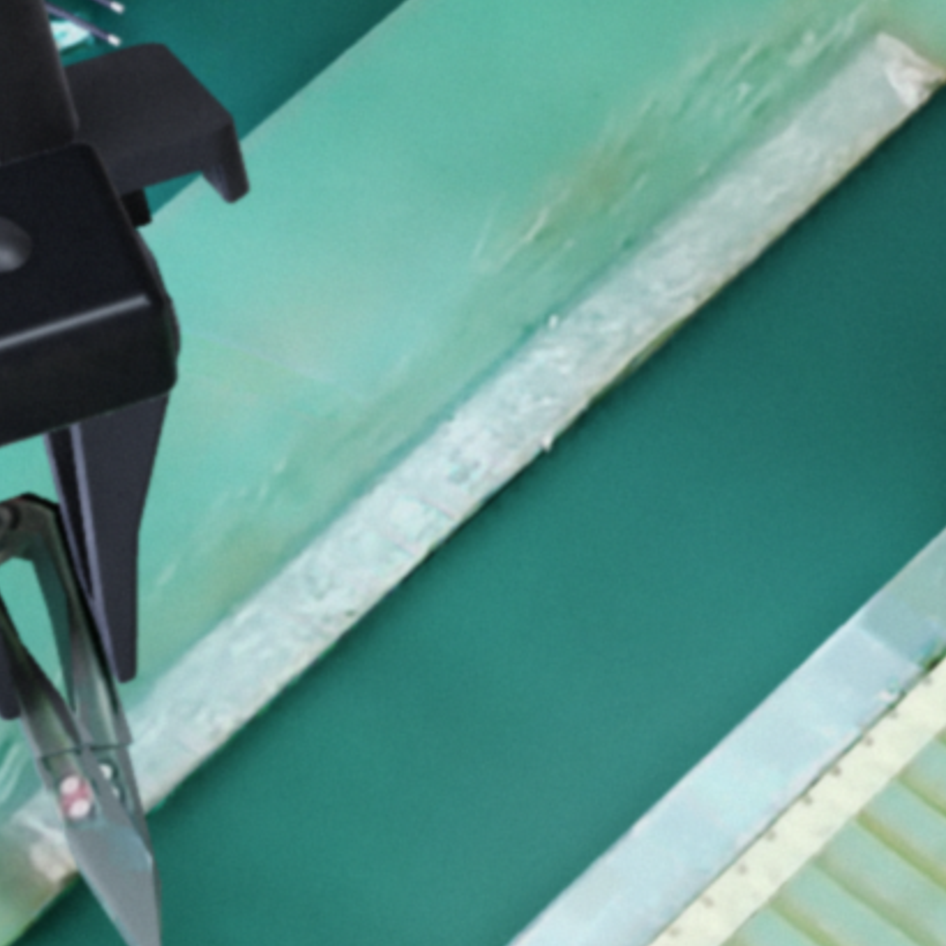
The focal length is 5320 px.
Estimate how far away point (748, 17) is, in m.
1.108
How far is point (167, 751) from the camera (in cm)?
100.5
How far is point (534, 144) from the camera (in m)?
1.090
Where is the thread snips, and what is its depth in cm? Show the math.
Pixel: (49, 725)
Edge pixels: (32, 761), (129, 731)
Span in the image = sqrt((129 - 32)^2 + (761 - 731)^2) = 102 px
True span: about 1.8 cm
Distance = focal length * true span / span in the image = 5320 * 1.8 / 102 = 93.9 cm
